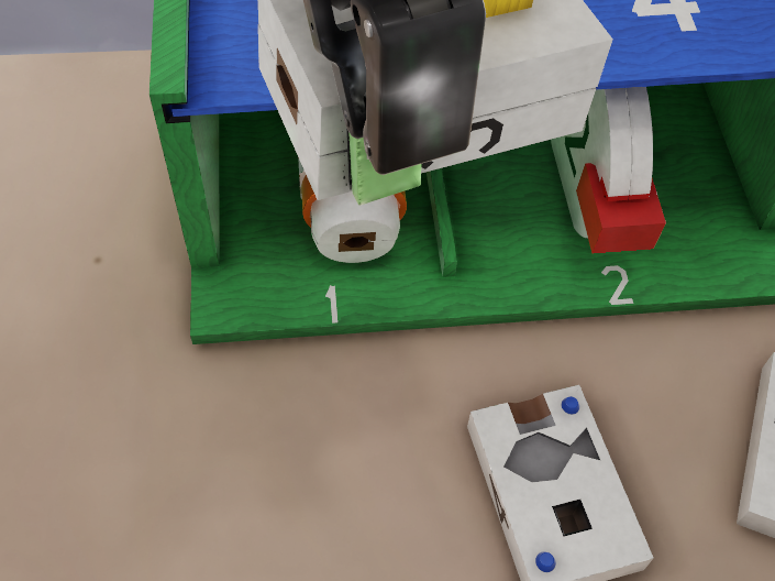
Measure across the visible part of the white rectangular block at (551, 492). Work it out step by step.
True size ≈ 6.8 cm
Opposite edges: (497, 511), (615, 470)
Apparent size = √((615 − 497)² + (511 − 470)²) = 125 px
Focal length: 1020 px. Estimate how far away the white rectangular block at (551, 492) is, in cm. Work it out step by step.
Depth = focal length × true size ÷ apparent size = 1020 × 6.8 ÷ 125 = 55.5 cm
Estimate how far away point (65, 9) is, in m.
2.092
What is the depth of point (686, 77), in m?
0.535
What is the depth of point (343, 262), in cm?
65.2
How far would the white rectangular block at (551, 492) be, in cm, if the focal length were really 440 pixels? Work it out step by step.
Depth = focal length × true size ÷ apparent size = 440 × 6.8 ÷ 125 = 23.9 cm
